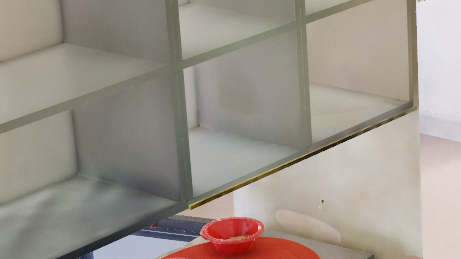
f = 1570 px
**Question:** Can you estimate how wide the red bowl at pixel x=221, y=231 actually is? In metres, please. Number only.
**Answer:** 0.14

**Question:** What is the depth value of the red bowl at pixel x=221, y=231? In metres, please. Number only.
**Answer:** 3.67

